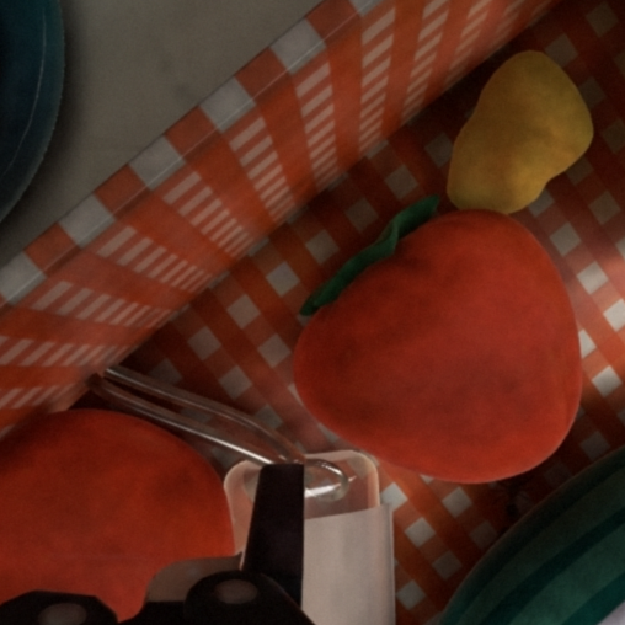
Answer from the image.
[request] how far do my fingers have to go to hit the spot at [550, 183], each way
A) right by 2.0 centimetres, up by 3.9 centimetres, forward by 7.2 centimetres
B) right by 2.0 centimetres, down by 3.9 centimetres, forward by 7.2 centimetres
[reply] A)
[request] By how much, and which way, is the red toy near [432, 325] off to the side of the gripper, in cm?
[reply] Left by 0.9 centimetres
[request] Check the wrist cam and decide if the hand goes up or down to aim at the red toy near [432, 325].
A) down
B) up
[reply] B)
[request] Is the red toy near [432, 325] beyond where the jaws end up after a 1 centimetre advance along their pointing direction?
A) Yes
B) No
[reply] A)
